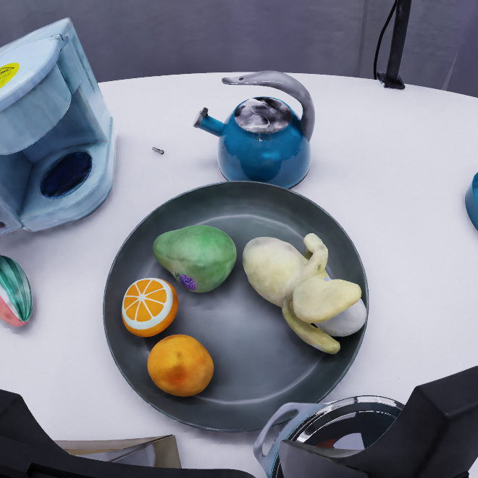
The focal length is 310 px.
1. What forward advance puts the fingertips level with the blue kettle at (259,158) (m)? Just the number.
0.235
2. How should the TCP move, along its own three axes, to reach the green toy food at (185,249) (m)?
left 0.025, then up 0.062, then forward 0.160
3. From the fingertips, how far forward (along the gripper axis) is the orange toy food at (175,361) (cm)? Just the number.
10.4
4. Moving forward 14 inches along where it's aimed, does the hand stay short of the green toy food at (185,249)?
no
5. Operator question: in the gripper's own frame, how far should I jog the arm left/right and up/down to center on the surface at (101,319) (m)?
left 0.122, then down 0.025
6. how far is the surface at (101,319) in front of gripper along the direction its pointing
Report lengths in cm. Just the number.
18.7
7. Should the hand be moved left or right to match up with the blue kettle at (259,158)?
right
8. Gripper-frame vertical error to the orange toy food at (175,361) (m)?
down 0.016
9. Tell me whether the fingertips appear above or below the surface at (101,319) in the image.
below
